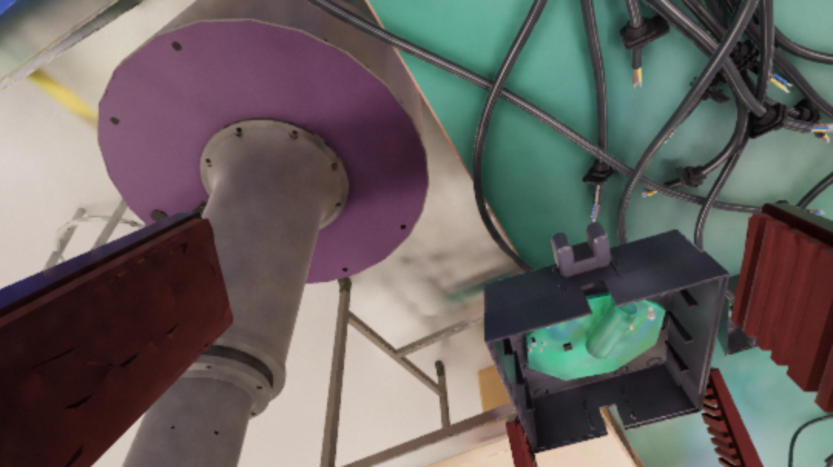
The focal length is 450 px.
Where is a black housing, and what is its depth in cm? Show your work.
Location: (640, 298)
Edges: (492, 356), (724, 297)
Span in the image = sqrt((724 - 492)**2 + (356 - 297)**2) = 239 px
Actual span ~ 7.4 cm
Depth = focal length * actual span / span in the image = 450 * 7.4 / 239 = 13.9 cm
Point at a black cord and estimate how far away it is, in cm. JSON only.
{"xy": [699, 171], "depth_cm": 28.4}
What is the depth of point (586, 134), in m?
0.281
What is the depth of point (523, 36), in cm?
21.7
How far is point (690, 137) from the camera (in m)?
0.292
